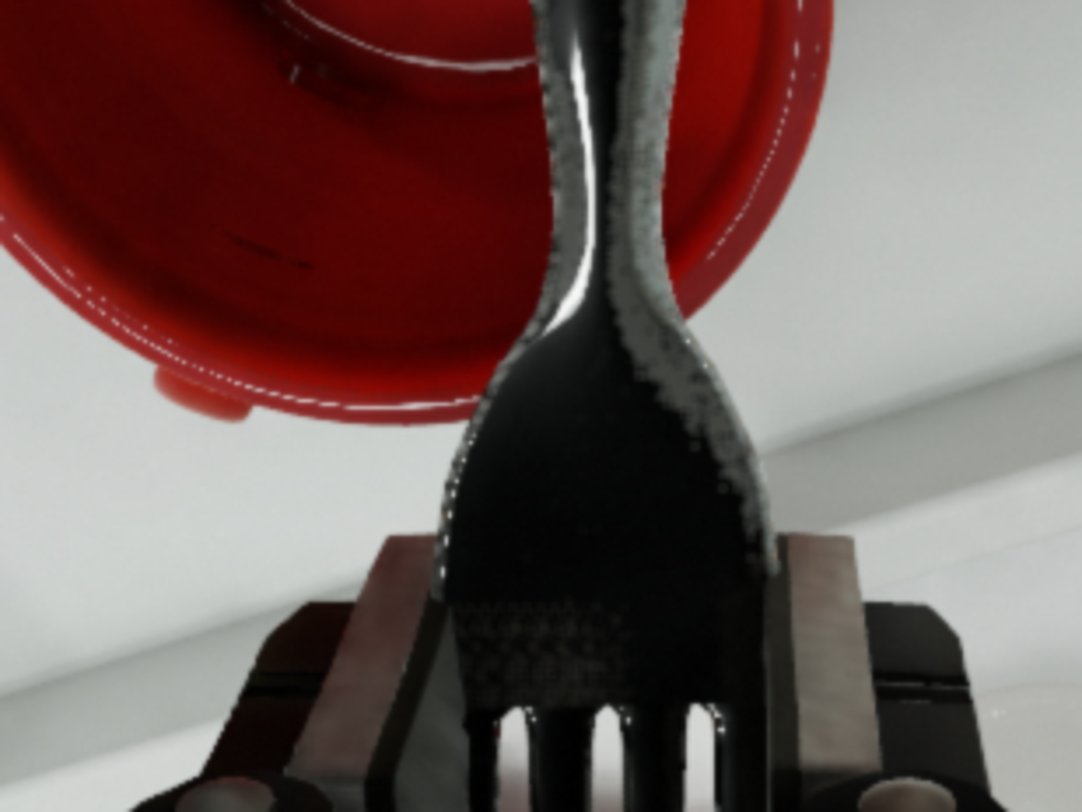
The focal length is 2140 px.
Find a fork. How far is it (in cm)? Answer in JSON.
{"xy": [639, 446], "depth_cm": 14.4}
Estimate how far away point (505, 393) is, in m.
0.142
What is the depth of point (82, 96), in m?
0.233
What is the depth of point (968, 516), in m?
0.302
